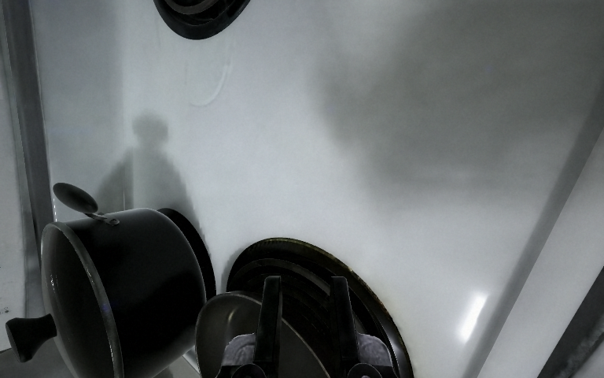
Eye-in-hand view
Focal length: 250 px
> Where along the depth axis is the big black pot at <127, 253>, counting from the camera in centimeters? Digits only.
28.1
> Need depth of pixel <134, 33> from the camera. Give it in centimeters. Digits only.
37.3
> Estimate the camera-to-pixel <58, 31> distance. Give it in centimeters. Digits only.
33.4
